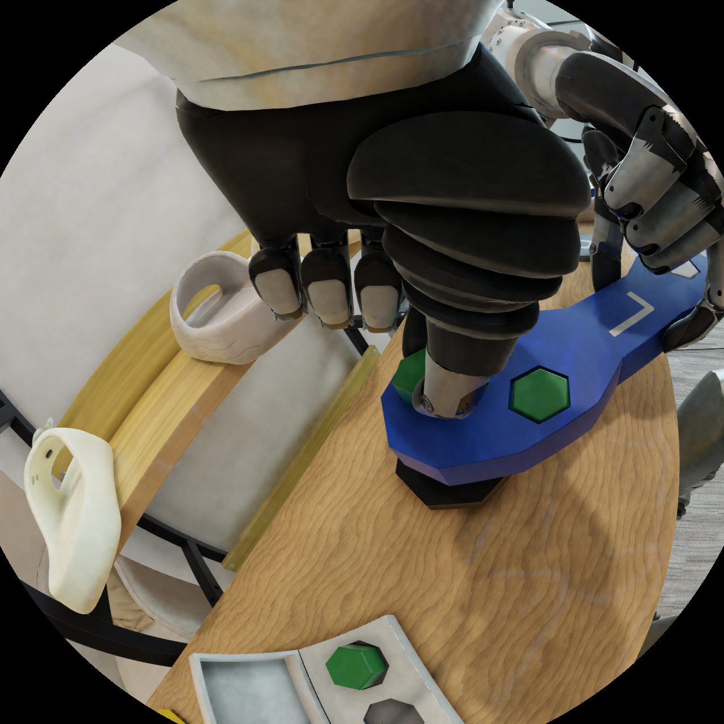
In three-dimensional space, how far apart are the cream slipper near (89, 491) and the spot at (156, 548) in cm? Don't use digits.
Forty-one centimetres

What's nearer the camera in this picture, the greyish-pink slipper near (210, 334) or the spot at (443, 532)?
The spot at (443, 532)

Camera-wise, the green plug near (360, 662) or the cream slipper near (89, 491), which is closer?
The green plug

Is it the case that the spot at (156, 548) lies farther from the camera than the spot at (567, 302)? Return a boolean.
True

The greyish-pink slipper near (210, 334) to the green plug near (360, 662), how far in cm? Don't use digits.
Nineteen centimetres

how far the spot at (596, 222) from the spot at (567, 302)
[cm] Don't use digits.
Eleven centimetres

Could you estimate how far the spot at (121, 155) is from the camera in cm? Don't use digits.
Twenty-five centimetres

